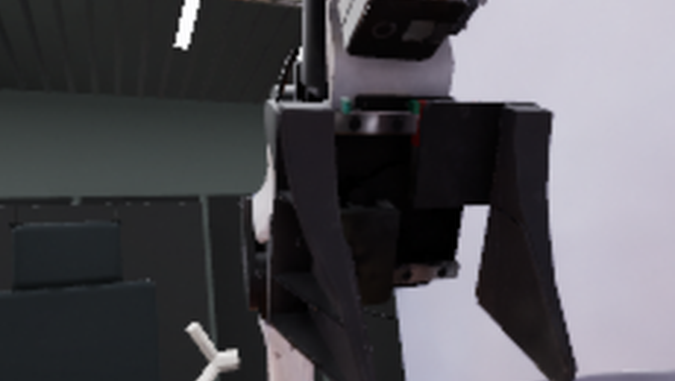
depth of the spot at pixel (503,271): 244 mm.
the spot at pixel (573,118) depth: 631 mm.
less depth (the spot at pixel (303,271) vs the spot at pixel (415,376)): The spot at pixel (303,271).
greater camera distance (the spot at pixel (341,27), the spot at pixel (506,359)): The spot at pixel (506,359).
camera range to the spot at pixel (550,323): 210 mm.
